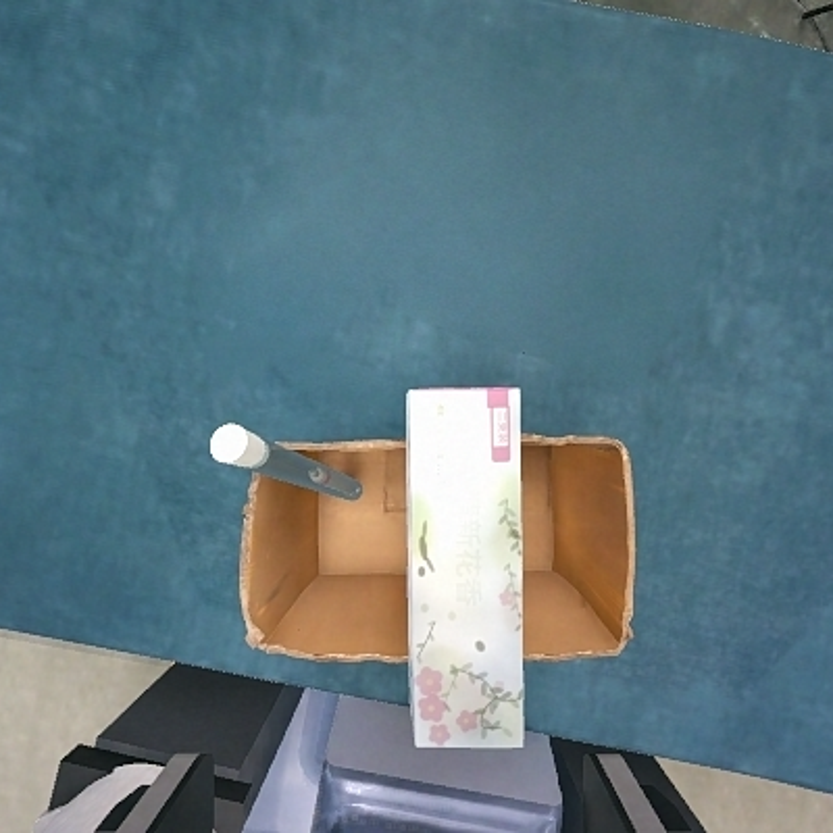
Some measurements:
gripper has to go left to reach the white long carton located at (446, 509)?
No.

The clear tube located at (309, 469) left of the gripper?
Yes.

Q: how far are the fingertips from the spot at pixel (367, 619)? Roughly is fine.
~9 inches.

side-to-side offset of the spot at pixel (567, 529) from fingertips
Roughly is fine.
Right by 5 inches.

Gripper needs to face the spot at pixel (463, 261). What's the shift across and up/down? Roughly is fine.
Right by 2 inches; up by 9 inches.

how far in front of the tool tip is the spot at pixel (463, 261), along the approach
Roughly is fine.
~14 inches.

Along the approach vector, what's the offset from the TCP to the white long carton located at (446, 509)? Roughly is fine.
~5 inches.

